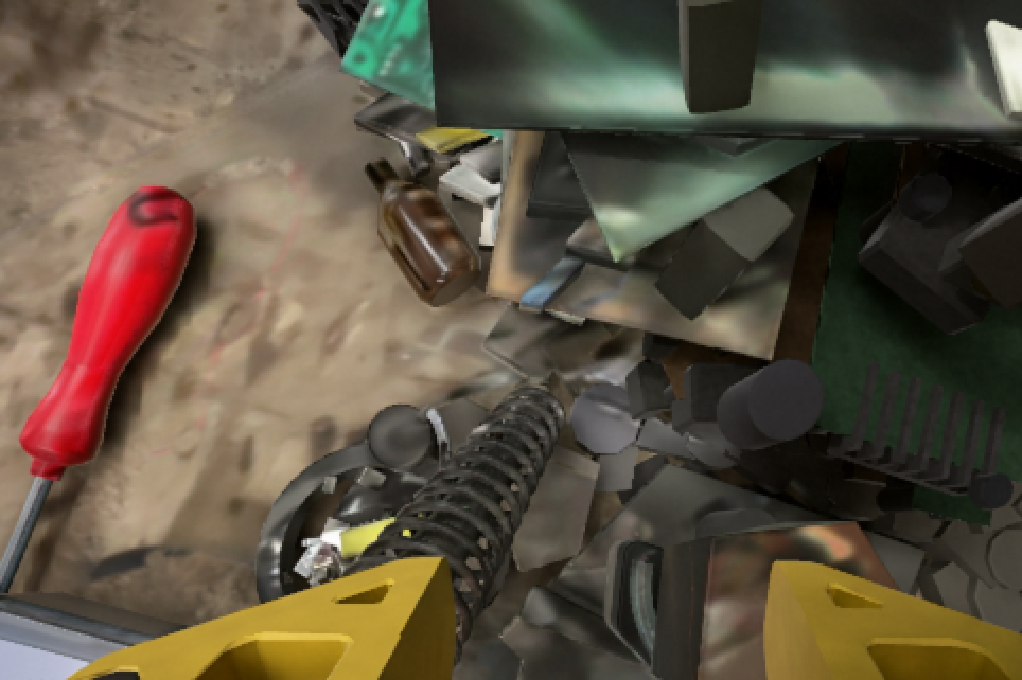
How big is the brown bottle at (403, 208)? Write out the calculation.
Real span: about 6.3 cm
Endpoints: (371, 159), (460, 294)
Apparent span = sqrt((460 - 371)^2 + (294 - 159)^2) = 162 px
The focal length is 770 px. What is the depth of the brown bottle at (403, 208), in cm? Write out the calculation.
Depth = focal length * real span / apparent span = 770 * 6.3 / 162 = 29.9 cm
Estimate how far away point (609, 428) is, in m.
0.311
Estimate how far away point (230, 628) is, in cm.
7.1
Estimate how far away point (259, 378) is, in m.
0.304
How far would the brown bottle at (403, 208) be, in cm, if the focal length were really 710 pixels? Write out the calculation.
Depth = focal length * real span / apparent span = 710 * 6.3 / 162 = 27.6 cm
